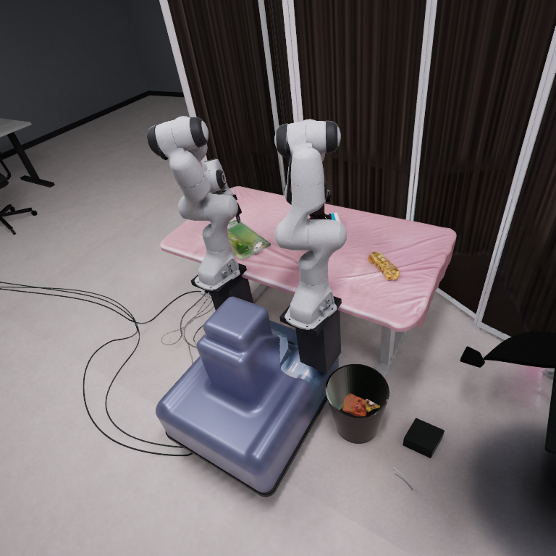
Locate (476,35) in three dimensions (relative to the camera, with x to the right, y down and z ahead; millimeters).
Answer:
(851, -1040, 1698)

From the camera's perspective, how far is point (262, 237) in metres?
2.075

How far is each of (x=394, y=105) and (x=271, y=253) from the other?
1.067 meters

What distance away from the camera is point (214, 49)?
250.2cm

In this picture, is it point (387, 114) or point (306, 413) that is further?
point (387, 114)

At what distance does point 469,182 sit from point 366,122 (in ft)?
2.109

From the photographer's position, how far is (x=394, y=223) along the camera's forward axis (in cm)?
202.0

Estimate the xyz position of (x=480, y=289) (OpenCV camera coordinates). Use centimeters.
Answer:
(114.7, 6.4, 224.0)

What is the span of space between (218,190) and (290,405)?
3.283 ft

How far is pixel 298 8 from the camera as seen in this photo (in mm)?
1905

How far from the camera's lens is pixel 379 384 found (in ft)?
6.186

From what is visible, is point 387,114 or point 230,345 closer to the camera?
point 230,345

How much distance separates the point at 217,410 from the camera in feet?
5.648

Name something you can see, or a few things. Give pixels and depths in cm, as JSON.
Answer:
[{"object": "black block", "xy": [427, 444], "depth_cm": 180.3}, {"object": "yellow gold snack package", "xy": [392, 272], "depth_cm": 170.1}]

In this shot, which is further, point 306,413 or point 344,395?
point 344,395

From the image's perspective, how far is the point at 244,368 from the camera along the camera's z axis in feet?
5.064

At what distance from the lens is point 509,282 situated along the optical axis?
204.2 cm

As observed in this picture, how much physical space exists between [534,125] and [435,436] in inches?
55.30
